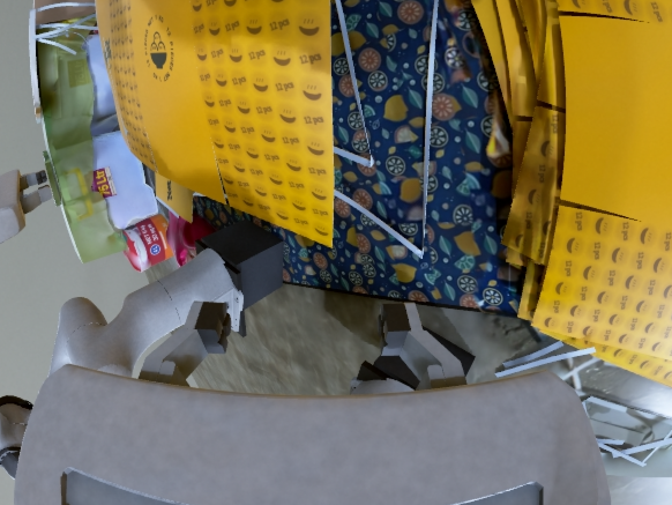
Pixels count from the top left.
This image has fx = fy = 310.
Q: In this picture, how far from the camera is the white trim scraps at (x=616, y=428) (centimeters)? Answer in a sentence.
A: The z-distance from the camera to the white trim scraps at (x=616, y=428) is 33.4cm.
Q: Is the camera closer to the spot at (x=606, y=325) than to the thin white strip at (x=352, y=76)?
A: Yep.
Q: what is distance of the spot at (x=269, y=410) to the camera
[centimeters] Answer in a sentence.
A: The distance from the camera to the spot at (x=269, y=410) is 8.2cm.
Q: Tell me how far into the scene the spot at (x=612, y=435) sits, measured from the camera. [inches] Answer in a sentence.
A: The camera is separated from the spot at (x=612, y=435) by 13.4in.
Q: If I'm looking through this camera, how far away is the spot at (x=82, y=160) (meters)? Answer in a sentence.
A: The estimated depth of the spot at (x=82, y=160) from the camera is 0.871m.
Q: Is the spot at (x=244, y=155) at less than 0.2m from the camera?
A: Nope.
